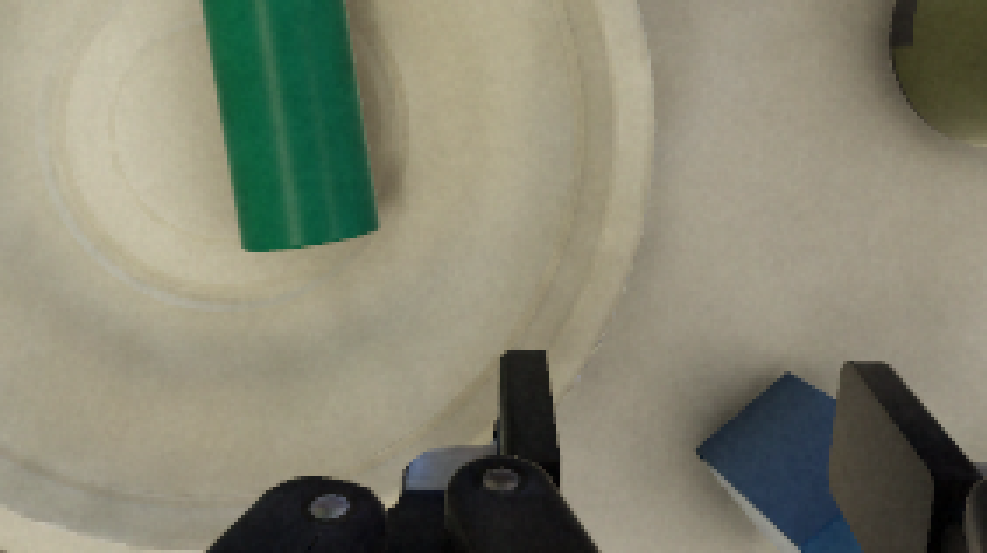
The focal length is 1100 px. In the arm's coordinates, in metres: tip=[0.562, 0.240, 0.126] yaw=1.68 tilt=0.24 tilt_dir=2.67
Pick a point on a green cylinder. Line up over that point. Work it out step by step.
Green cylinder: pixel (288, 138)
Going straight down, the gripper lands at: (569, 306)
Error right in the image ≈ -0.063 m
Error up in the image ≈ 0.038 m
Image right, in the arm's axes = (cos(yaw), sin(yaw)) = (cos(1.68), sin(1.68)) = (-0.109, 0.994)
Image up, in the arm's axes = (-sin(yaw), cos(yaw)) = (-0.994, -0.109)
Move = error right × image right + error up × image up = -0.063 × (-0.109, 0.994) + 0.038 × (-0.994, -0.109) = (-0.031, -0.067) m
Goal = tip + move = (0.562, 0.240) + (-0.031, -0.067) = (0.531, 0.173) m
Distance to move = √((-0.031)² + (-0.067)²) = 0.074 m
Lined up before moving (within 0.02 m)? 0.074 ≥ 0.02, so no
